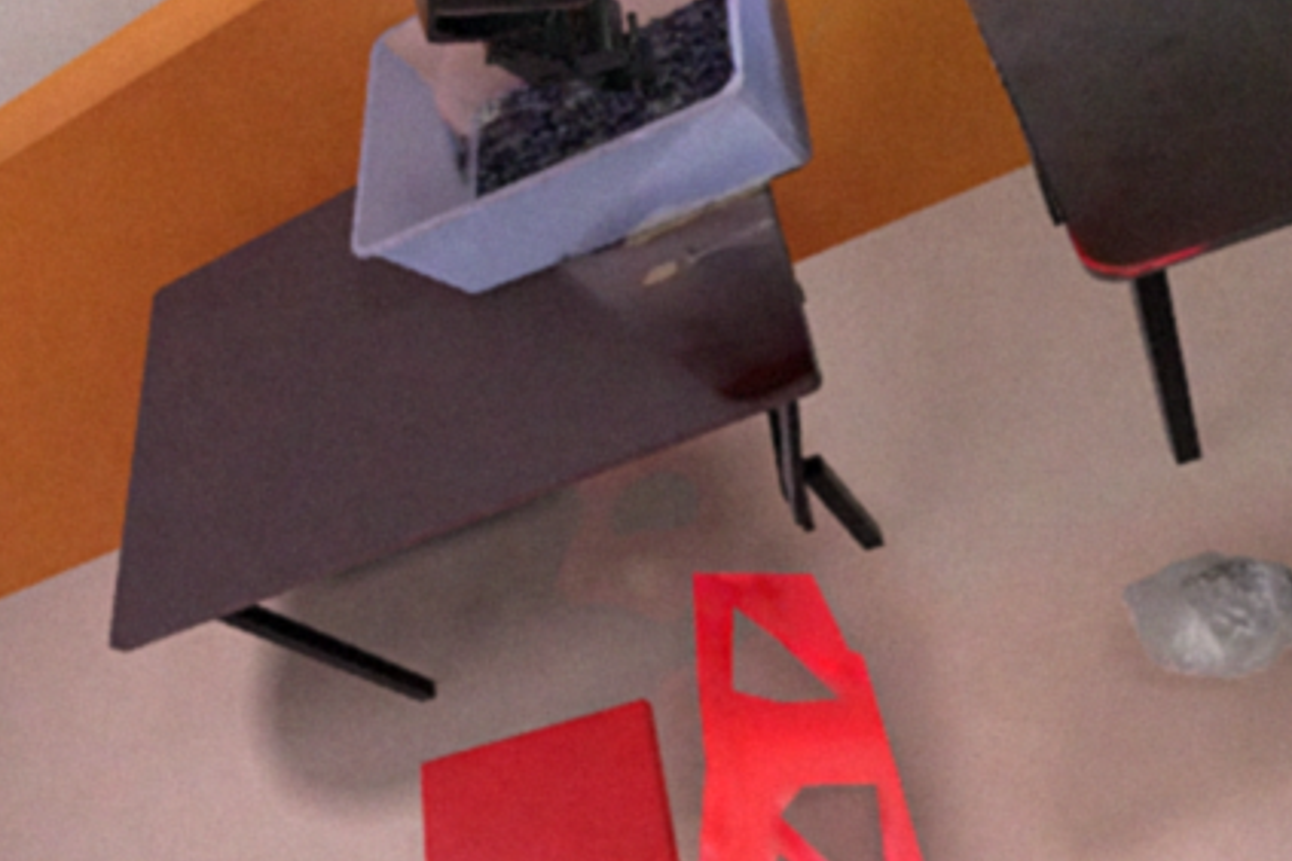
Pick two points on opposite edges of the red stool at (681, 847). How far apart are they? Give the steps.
True size ≈ 51.9 cm
Opposite edges: (424, 857), (915, 839)
Size in the image = √((915 − 424)² + (857 − 839)²) = 491 px
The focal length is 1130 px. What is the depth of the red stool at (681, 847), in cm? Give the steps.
Distance = focal length × true size ÷ size in the image = 1130 × 51.9 ÷ 491 = 119.4 cm
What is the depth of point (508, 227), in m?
1.060
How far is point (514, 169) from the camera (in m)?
1.170
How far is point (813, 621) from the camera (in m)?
1.322
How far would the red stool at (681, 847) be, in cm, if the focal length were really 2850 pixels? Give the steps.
Distance = focal length × true size ÷ size in the image = 2850 × 51.9 ÷ 491 = 301.3 cm
